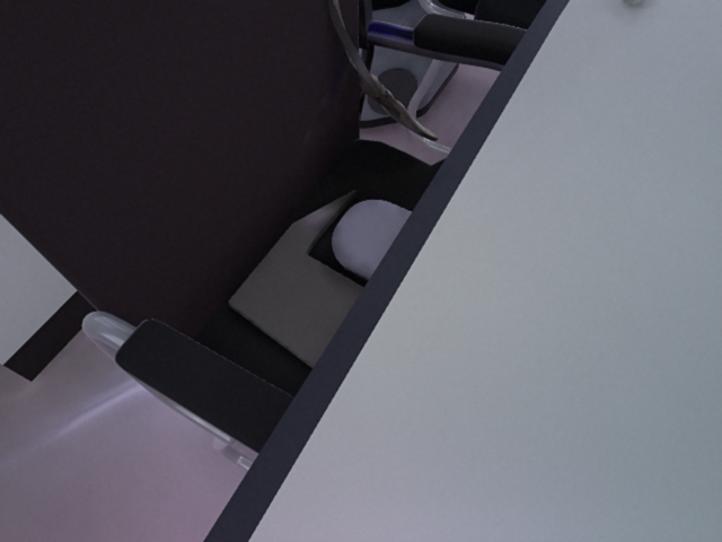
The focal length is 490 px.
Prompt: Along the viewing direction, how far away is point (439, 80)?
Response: 139.6 cm

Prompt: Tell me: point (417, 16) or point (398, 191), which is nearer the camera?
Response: point (398, 191)

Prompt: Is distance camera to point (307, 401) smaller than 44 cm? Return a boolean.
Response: true

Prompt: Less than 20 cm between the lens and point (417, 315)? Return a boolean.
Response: false

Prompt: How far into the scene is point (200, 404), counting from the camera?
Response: 34.7 cm

